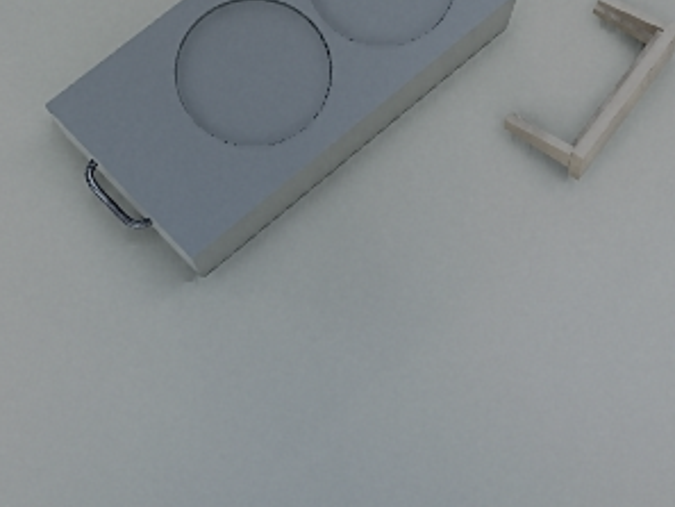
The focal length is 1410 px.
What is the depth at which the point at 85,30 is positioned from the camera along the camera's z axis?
0.878 m

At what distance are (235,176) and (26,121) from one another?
155 mm

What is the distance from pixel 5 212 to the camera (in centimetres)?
85.7

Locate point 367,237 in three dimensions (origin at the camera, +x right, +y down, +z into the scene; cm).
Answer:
(1.8, -1.0, 85.4)

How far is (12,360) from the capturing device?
84.1 cm

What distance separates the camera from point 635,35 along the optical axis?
865mm

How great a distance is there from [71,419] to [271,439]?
0.116 meters

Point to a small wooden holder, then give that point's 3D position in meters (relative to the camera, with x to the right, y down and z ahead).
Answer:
(610, 117), at (0.161, -0.080, 0.823)

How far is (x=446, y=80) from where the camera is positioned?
0.873 metres

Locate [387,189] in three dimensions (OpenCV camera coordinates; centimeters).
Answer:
(3.1, -3.9, 86.0)

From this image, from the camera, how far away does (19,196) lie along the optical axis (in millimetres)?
859

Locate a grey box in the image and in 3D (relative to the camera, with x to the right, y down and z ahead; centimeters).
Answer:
(321, 5), at (-0.9, -14.3, 81.5)

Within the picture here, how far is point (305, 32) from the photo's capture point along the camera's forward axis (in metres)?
0.811

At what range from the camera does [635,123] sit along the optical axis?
867 millimetres
